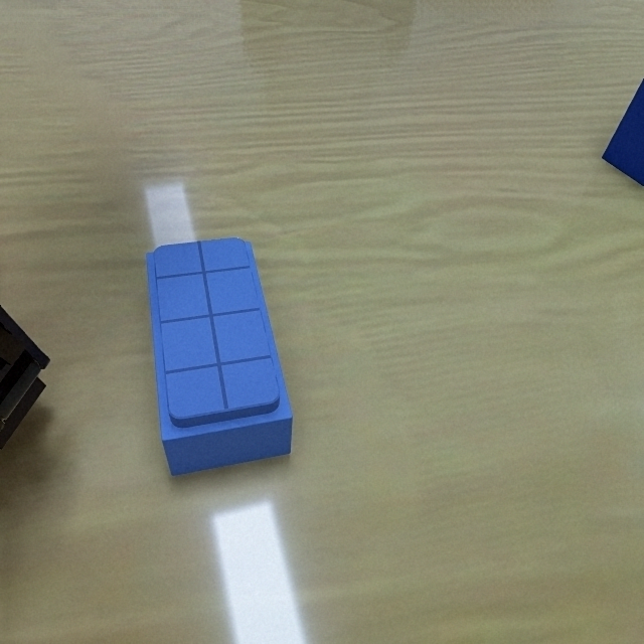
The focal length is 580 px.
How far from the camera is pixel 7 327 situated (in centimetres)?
10.9

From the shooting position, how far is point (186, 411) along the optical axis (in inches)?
5.32

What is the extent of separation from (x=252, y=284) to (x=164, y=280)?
24mm

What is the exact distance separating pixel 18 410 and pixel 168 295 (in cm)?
4.6

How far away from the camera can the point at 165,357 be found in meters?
0.144

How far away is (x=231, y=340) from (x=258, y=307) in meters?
0.013

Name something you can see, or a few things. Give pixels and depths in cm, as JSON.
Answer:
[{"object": "long blue brick", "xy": [242, 374], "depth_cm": 14.3}]

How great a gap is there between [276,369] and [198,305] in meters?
0.028

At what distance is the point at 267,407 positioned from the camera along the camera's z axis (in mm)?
139

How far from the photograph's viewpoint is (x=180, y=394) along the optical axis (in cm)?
13.8

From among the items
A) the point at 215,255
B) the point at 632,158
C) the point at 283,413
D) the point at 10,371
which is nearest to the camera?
the point at 10,371

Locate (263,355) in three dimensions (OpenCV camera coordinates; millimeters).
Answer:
(-15, 9, 147)

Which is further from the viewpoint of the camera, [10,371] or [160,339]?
[160,339]

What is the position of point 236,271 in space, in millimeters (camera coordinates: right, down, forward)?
(-24, -14, 165)

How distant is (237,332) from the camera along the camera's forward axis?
0.495ft

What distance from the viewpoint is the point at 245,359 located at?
0.145 metres

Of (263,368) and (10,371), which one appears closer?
(10,371)

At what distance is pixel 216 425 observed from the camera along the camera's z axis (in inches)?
5.46
